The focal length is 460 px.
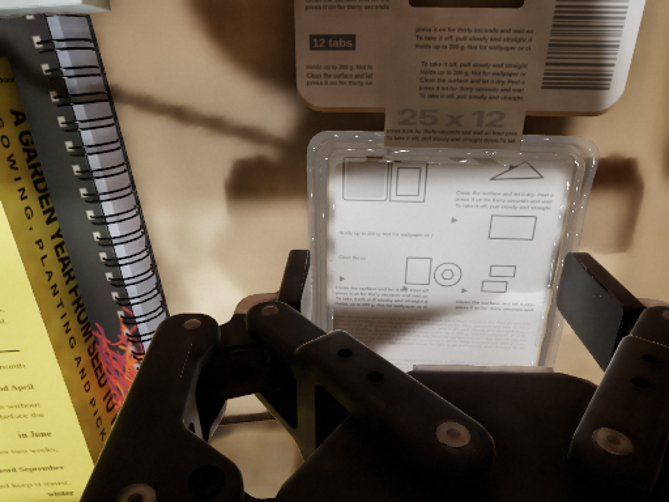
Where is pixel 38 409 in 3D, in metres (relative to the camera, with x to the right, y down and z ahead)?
(-0.113, 0.061, 0.175)

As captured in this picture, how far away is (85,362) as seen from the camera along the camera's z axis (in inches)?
7.27

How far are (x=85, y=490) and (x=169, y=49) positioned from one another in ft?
0.465

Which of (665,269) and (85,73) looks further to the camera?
(665,269)

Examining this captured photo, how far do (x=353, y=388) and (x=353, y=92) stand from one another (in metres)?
0.095

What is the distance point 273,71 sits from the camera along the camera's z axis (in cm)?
16.1

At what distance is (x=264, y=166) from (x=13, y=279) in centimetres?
9.4

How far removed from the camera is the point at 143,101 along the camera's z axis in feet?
0.550

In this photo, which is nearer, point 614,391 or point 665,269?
point 614,391

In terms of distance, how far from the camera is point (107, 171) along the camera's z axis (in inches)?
6.65

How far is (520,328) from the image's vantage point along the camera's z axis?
0.172m

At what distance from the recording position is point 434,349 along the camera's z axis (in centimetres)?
17.8

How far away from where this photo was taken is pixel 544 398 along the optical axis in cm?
9.1

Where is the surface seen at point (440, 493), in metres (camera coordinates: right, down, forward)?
(0.017, 0.038, 0.072)

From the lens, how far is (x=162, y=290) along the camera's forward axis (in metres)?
0.195

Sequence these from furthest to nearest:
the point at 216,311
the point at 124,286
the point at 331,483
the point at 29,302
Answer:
the point at 216,311
the point at 124,286
the point at 29,302
the point at 331,483
